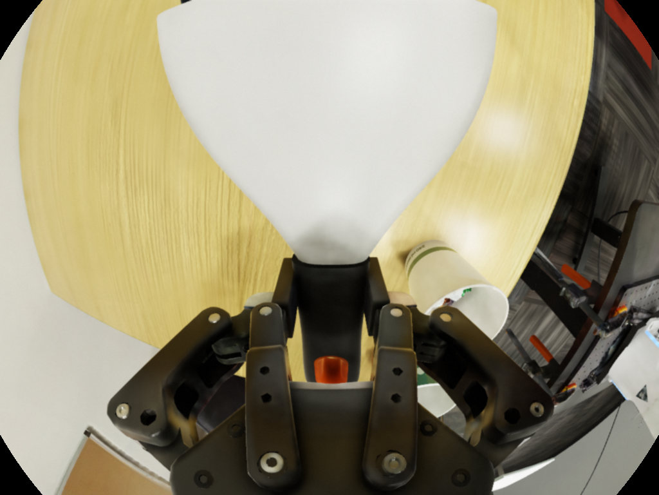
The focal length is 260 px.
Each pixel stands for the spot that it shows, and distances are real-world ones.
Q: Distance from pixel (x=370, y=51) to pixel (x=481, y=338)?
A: About 4.2 inches.
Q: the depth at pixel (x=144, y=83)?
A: About 7.9 inches.
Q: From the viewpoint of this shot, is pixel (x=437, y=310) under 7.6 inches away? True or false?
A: True.
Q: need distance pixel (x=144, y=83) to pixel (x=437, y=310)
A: About 13.5 inches.
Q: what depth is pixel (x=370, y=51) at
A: About 2.9 inches.
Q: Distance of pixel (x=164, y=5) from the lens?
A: About 6.2 inches.
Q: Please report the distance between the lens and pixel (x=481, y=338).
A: About 3.0 inches.
